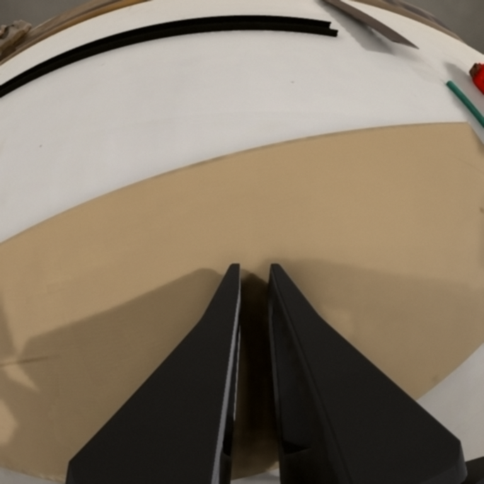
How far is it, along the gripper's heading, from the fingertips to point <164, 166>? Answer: 5.0 centimetres
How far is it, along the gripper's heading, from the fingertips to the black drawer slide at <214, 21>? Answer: 19.2 centimetres
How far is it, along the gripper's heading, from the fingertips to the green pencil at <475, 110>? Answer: 12.1 centimetres
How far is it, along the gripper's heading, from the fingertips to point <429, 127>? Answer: 8.4 centimetres
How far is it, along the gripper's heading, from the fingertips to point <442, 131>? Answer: 8.4 centimetres
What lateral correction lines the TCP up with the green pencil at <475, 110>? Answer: Right 21.4 centimetres
